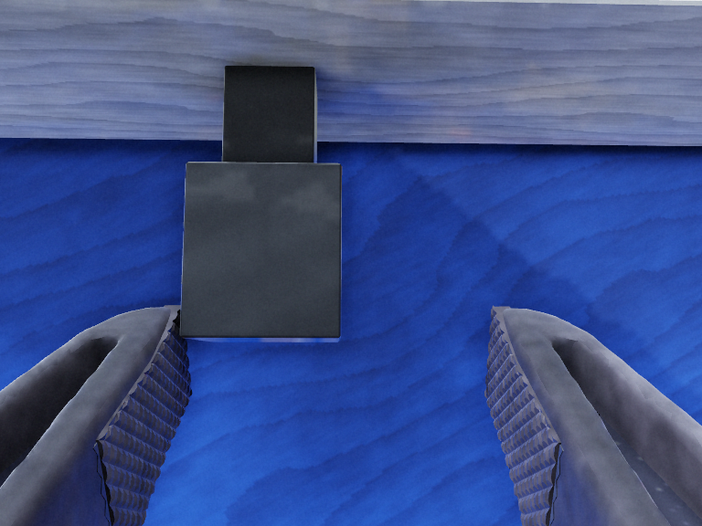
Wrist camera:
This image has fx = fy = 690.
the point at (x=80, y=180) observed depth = 110 mm
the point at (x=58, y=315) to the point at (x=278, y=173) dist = 55 mm
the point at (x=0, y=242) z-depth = 109 mm
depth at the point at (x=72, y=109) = 91 mm
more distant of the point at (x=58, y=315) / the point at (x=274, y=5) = the point at (x=58, y=315)
